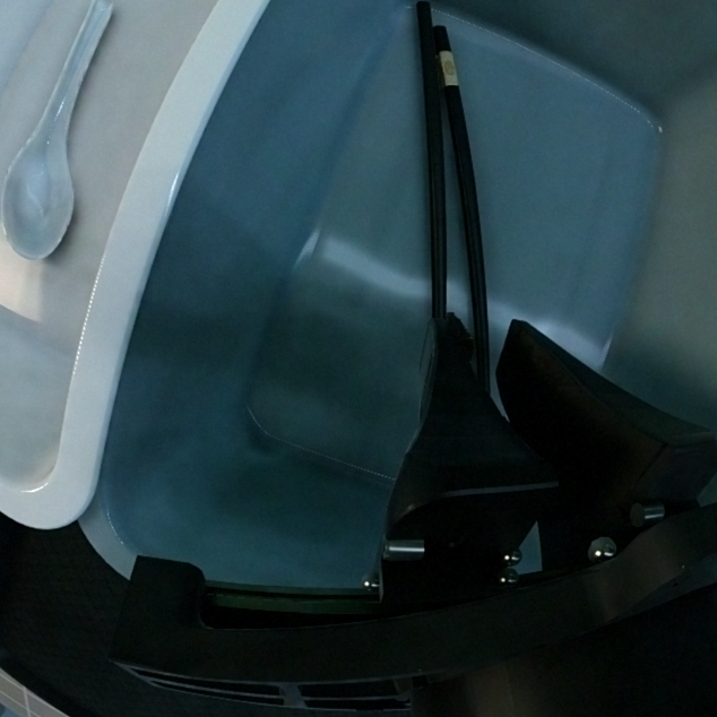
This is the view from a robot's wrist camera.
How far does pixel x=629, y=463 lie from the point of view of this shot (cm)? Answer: 6.7cm
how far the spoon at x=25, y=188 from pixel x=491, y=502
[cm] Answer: 23.7cm
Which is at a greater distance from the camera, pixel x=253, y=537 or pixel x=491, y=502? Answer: pixel x=253, y=537
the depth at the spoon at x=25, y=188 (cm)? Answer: 15.9cm
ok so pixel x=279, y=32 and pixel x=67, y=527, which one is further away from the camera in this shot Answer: pixel x=67, y=527
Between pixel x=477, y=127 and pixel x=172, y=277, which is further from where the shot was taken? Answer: pixel x=477, y=127
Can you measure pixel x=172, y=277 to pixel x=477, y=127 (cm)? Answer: 15.6cm
